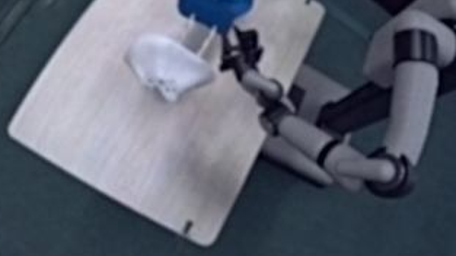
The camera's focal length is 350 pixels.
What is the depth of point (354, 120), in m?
1.236
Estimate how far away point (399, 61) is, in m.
0.530
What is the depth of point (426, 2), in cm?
61.6
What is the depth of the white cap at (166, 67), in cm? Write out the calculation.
Actual size ≈ 15.5 cm
Edge pixels: (129, 43), (197, 88)
Apparent size = √((197 - 129)² + (88 - 43)²) = 82 px
Distance from the camera = focal length · actual size / apparent size = 350 · 15.5 / 82 = 66.2 cm
